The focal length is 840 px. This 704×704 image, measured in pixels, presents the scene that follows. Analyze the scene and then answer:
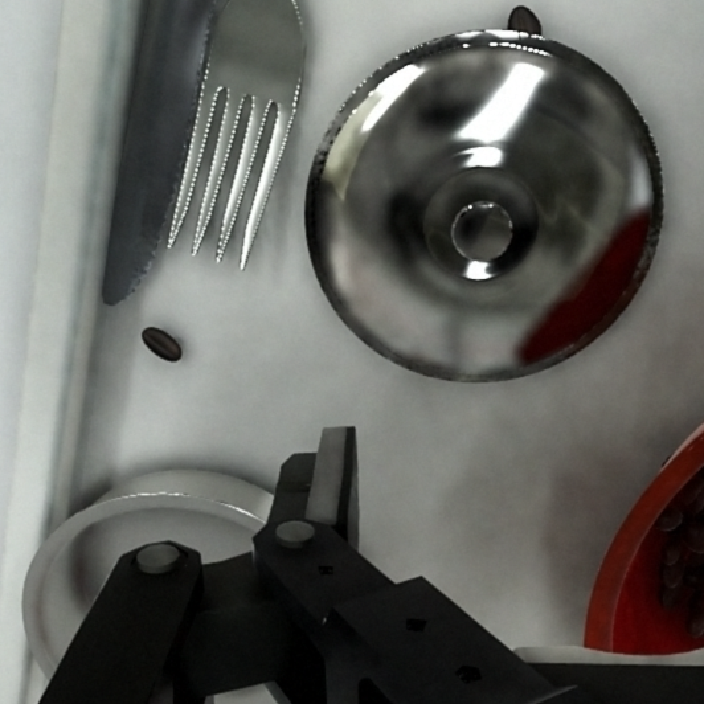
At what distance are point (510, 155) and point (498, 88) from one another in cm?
1.6

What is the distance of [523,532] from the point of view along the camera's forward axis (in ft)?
0.86

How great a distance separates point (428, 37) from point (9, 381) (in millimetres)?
161

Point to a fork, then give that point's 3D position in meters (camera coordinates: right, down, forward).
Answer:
(254,39), at (-0.024, -0.077, 0.212)

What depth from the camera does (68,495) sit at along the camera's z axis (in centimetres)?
26.2

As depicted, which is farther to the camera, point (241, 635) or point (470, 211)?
point (470, 211)

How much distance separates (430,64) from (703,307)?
0.10m

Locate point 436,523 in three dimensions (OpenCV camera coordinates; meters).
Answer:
(0.026, 0.054, 0.263)

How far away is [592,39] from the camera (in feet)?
0.69

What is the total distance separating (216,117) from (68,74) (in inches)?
1.58

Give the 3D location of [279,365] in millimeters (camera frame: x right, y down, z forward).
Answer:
(-21, 4, 248)

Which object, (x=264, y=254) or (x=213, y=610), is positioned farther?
(x=264, y=254)

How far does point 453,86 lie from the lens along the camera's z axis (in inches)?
8.28

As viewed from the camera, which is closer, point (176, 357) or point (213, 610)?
point (213, 610)

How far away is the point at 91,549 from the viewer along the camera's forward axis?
27.5 centimetres

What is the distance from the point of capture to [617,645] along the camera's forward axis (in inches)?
8.67

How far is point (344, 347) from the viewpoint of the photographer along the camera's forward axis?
9.61 inches

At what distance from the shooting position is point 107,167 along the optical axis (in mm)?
216
